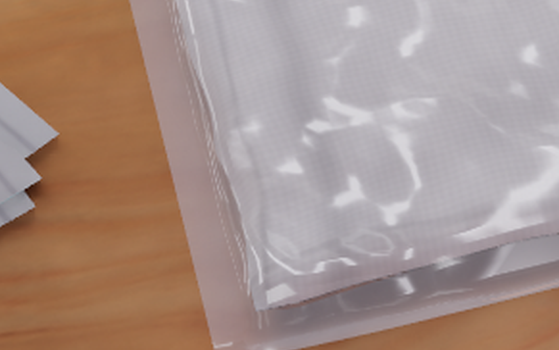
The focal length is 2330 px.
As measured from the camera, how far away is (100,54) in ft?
1.253

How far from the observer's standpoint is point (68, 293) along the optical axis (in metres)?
0.352

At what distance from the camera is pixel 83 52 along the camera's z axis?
38.2 cm

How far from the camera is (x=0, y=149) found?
1.208ft

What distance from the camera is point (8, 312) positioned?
351 mm

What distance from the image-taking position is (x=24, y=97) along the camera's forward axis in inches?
14.87

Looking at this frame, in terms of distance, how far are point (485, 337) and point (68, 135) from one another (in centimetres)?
7.7

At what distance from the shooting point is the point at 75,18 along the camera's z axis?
38.8 centimetres

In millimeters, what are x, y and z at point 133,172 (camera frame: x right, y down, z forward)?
(-23, 0, 365)

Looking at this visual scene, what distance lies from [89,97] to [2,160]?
1.9 centimetres

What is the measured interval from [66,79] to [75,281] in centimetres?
4.1

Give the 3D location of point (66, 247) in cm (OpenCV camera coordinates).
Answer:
(-3.3, 1.1, 35.8)

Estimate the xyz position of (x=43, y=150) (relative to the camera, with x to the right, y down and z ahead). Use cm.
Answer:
(-3.7, -0.4, 37.0)

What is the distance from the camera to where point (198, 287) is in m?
0.350

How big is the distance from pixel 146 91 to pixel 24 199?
28 mm

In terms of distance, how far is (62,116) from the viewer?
374 millimetres
